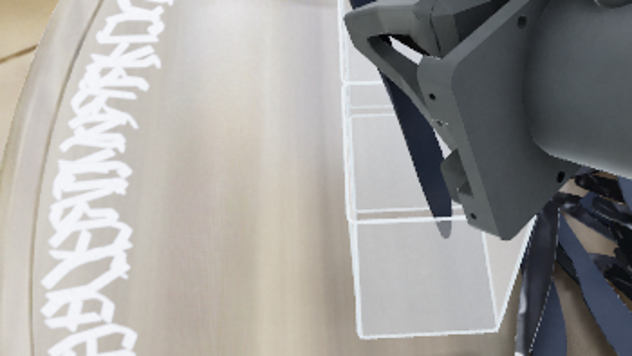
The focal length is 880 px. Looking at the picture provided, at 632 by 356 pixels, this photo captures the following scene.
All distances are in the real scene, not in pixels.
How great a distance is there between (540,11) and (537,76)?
1.9 centimetres

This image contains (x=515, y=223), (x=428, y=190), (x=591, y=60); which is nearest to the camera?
(x=591, y=60)

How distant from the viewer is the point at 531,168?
260 millimetres

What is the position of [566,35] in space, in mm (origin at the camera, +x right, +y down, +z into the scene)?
(69, -39, 235)

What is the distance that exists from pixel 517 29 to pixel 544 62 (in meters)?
0.012

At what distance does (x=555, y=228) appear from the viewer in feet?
1.429

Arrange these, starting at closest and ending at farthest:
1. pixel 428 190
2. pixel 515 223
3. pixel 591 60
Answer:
pixel 591 60 → pixel 515 223 → pixel 428 190

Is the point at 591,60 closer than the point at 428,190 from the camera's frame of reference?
Yes

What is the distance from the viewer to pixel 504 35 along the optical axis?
0.236m

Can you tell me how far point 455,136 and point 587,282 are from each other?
0.682 feet

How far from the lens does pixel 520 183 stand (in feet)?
0.848

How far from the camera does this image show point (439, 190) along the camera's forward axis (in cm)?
38.4

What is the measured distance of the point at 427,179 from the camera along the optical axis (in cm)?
37.6

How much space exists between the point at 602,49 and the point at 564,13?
0.060ft

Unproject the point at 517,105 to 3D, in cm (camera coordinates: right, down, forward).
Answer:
(5.8, -2.1, 24.7)

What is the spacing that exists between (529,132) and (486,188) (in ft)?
0.074

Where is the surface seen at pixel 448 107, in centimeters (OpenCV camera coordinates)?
(3.6, -1.9, 23.5)

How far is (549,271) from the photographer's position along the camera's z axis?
1.376 feet

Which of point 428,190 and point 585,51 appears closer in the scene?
point 585,51

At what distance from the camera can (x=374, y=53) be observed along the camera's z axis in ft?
1.059

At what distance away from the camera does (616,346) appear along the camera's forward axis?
39.3cm
